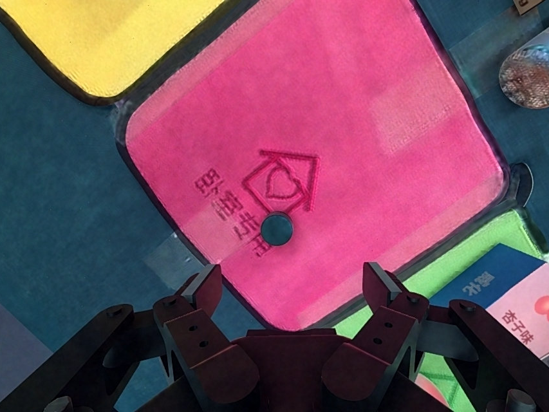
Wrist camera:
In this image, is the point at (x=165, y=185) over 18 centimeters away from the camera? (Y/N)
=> Y.
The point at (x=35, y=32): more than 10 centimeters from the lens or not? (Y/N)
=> Y.
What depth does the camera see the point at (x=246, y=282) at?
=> 25.9 centimeters.
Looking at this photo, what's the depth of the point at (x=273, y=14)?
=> 21.1 centimeters.
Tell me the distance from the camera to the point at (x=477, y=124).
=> 21.1 centimeters.
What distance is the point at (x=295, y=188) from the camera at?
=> 23.6 centimeters.
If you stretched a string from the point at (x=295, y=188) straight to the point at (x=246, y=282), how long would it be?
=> 11.2 centimeters.
